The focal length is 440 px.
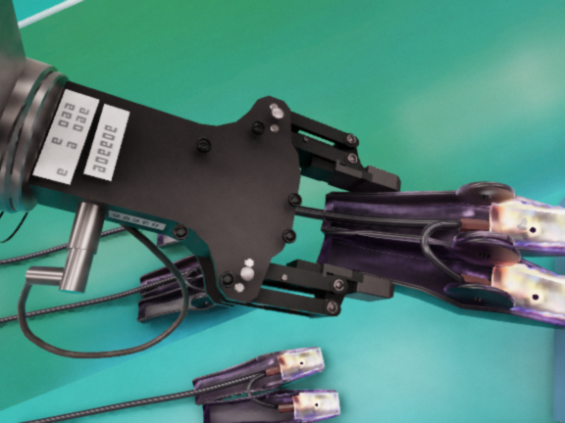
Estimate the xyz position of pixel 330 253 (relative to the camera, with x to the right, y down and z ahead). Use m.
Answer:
(0.024, 0.021, 0.226)

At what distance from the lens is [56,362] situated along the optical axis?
447 mm

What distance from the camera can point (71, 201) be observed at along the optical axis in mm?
163

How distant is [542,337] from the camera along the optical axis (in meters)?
0.352

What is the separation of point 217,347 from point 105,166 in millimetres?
290

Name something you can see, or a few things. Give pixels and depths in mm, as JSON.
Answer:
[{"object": "dark purple clamp", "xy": [425, 246], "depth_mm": 200}]

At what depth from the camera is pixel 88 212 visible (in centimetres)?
16.1

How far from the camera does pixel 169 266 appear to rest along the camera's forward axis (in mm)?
205

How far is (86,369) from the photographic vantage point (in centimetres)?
43.7

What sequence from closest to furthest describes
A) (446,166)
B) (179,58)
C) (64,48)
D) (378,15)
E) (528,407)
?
1. (528,407)
2. (446,166)
3. (378,15)
4. (179,58)
5. (64,48)

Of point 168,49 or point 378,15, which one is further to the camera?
point 168,49

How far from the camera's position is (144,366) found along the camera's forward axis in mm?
420

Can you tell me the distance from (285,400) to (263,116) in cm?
27.4

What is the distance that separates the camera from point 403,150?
447 mm

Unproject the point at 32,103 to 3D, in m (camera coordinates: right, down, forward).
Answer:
(-0.081, -0.035, 0.147)

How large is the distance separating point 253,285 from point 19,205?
8.7cm

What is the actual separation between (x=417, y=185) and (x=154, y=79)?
350 millimetres

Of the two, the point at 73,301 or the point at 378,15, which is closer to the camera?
the point at 73,301
